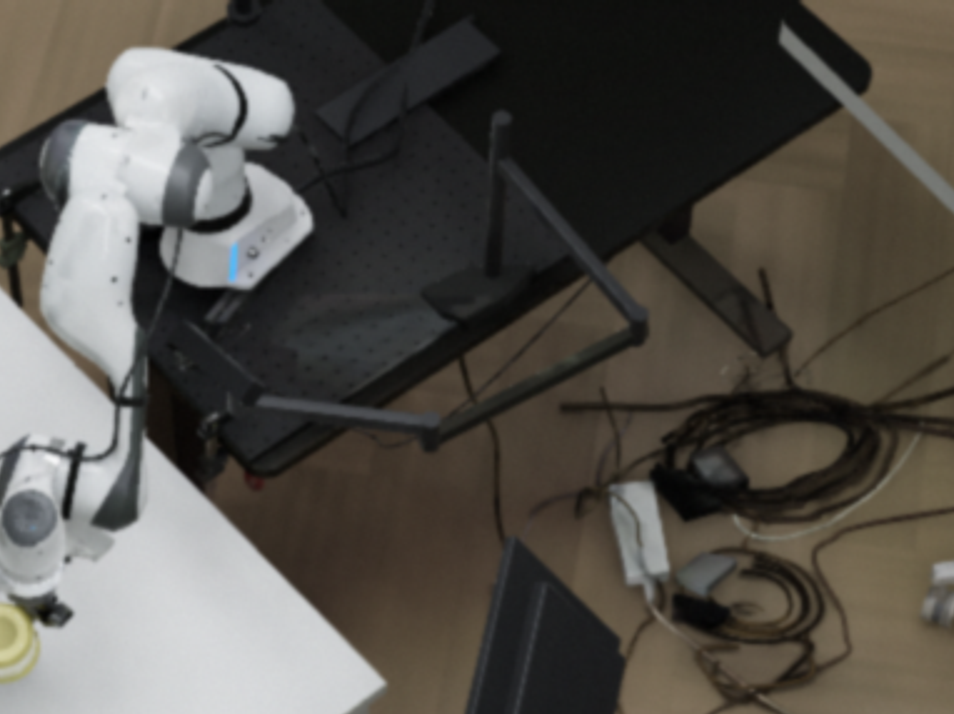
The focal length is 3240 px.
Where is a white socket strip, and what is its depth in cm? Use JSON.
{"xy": [638, 565], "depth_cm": 529.0}
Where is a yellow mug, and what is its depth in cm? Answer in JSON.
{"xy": [13, 650], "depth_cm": 422.8}
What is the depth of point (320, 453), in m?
5.44
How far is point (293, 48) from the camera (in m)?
4.93
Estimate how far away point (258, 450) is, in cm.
450.9
